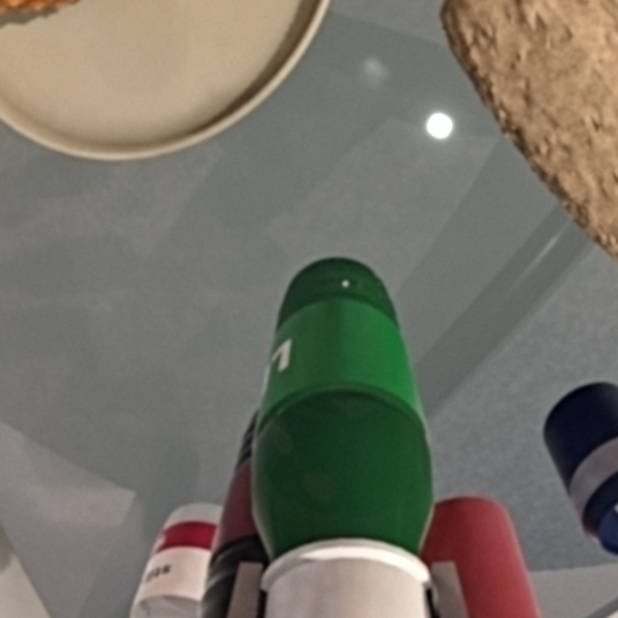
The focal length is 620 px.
**Question:** Where along the depth axis is the small green bottle at 317,490, counting from the camera?
(1) 738 mm
(2) 120 mm
(3) 220 mm
(4) 403 mm
**Answer:** (2) 120 mm

**Question:** Check whether the distance from the camera to the point at 123,68 is below 300 mm.
(1) Yes
(2) No
**Answer:** (1) Yes

**Question:** Camera-to-point at 583,75 range?
(1) 115 mm
(2) 209 mm
**Answer:** (2) 209 mm

